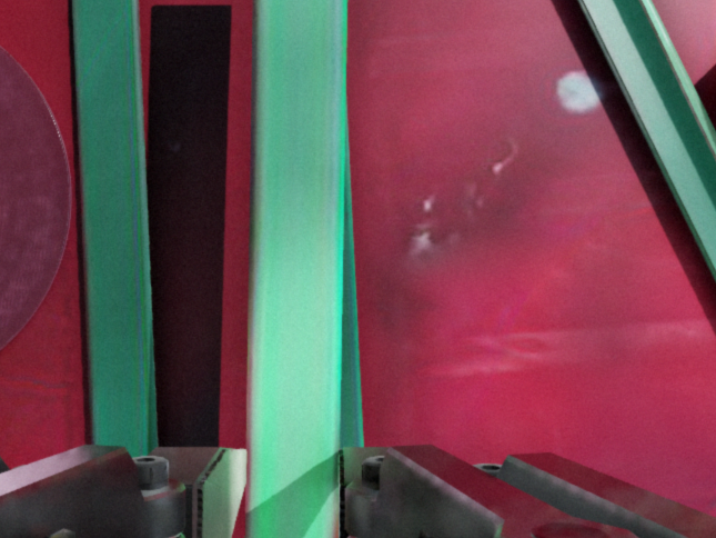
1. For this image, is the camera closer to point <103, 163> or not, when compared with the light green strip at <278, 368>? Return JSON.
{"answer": false}
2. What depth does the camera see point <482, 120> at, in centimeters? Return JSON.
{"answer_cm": 21}
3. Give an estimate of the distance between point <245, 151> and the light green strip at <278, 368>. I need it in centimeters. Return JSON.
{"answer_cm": 6}
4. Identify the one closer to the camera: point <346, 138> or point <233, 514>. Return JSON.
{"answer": "point <233, 514>"}
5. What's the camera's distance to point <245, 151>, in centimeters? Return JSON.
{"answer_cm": 21}
